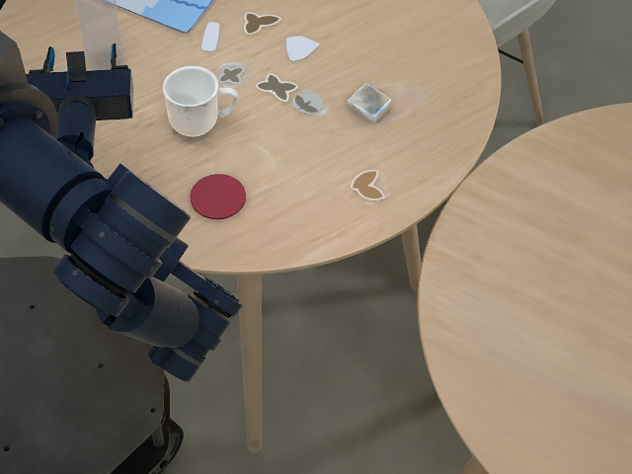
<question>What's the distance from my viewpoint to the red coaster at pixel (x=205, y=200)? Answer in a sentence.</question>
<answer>The red coaster at pixel (x=205, y=200) has a depth from the camera of 6.2 feet.</answer>
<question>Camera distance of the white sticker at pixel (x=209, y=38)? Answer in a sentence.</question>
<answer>Relative to the camera, the white sticker at pixel (x=209, y=38) sits at a depth of 7.0 feet.</answer>
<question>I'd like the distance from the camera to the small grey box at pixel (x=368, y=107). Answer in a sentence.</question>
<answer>Seen from the camera, the small grey box at pixel (x=368, y=107) lies at a depth of 6.6 feet.</answer>
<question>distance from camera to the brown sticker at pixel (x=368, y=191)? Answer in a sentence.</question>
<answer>From the viewpoint of this photo, the brown sticker at pixel (x=368, y=191) is 6.3 feet away.</answer>
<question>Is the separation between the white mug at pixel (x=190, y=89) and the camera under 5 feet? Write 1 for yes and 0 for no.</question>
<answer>0</answer>
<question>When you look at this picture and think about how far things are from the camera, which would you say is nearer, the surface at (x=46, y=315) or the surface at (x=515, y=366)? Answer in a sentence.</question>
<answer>Looking at the surface at (x=46, y=315) and the surface at (x=515, y=366), the camera sits closer to the surface at (x=515, y=366).</answer>
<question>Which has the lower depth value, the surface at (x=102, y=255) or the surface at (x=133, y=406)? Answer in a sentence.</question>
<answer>Comparing the surface at (x=102, y=255) and the surface at (x=133, y=406), the smaller distance from the camera belongs to the surface at (x=102, y=255).</answer>
